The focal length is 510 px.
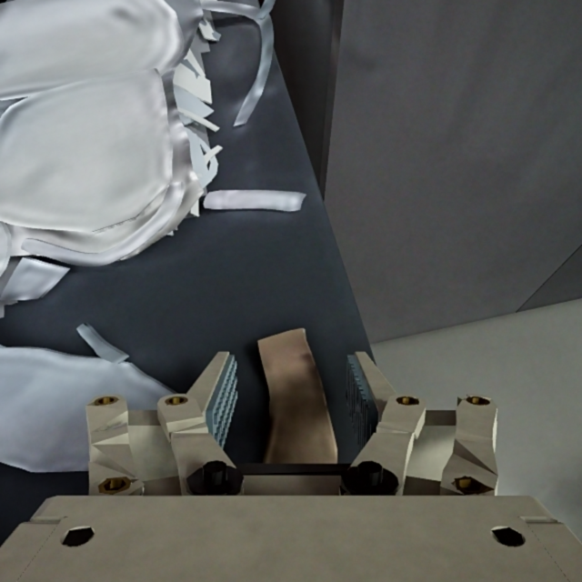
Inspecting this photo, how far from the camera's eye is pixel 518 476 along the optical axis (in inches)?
36.49

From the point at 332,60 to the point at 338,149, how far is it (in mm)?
92

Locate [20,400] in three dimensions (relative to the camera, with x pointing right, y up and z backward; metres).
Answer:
(-0.111, -0.045, -0.208)

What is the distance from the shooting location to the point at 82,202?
0.740 ft

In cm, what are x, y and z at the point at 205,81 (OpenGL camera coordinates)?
(-5.0, 12.3, -29.7)

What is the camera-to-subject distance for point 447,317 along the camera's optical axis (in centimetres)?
100.1

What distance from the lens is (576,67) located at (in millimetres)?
460

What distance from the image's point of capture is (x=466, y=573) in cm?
6.5

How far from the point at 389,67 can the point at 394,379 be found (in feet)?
2.314

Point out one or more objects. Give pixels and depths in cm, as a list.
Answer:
- dark grey panel (571, 277): 95.6 cm
- tan strip (286, 355): 21.3 cm

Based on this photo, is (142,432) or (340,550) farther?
(142,432)

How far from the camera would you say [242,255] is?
250 mm

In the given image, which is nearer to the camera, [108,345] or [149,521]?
[149,521]

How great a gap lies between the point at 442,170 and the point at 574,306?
70.1cm

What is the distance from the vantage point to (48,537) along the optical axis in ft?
0.235

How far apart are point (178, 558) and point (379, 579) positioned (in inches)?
1.04

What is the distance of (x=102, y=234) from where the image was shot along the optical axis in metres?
0.230

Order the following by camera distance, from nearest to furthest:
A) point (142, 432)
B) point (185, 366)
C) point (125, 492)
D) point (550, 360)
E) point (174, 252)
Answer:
1. point (125, 492)
2. point (142, 432)
3. point (185, 366)
4. point (174, 252)
5. point (550, 360)
